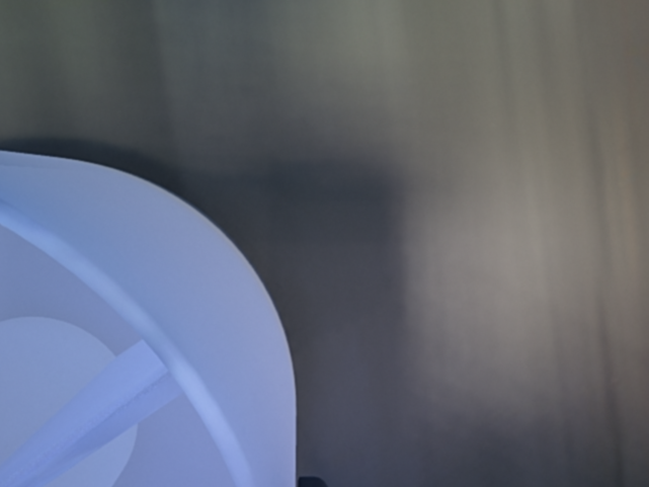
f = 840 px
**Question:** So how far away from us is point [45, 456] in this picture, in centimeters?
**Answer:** 9.3 cm

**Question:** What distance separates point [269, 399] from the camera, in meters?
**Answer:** 0.121 m

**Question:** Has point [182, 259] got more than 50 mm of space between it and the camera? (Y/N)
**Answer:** Y

